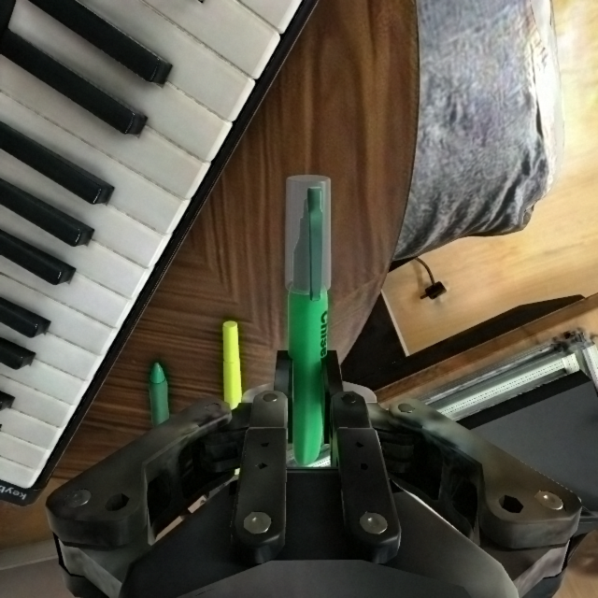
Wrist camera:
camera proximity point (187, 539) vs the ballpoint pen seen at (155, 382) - point (187, 539)
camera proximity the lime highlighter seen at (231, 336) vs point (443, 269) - the lime highlighter seen at (231, 336)
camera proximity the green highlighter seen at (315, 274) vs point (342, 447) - point (342, 447)
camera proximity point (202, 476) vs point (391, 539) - point (391, 539)
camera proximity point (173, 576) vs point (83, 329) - point (173, 576)
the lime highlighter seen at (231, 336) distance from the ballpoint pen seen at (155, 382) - 5.8 cm
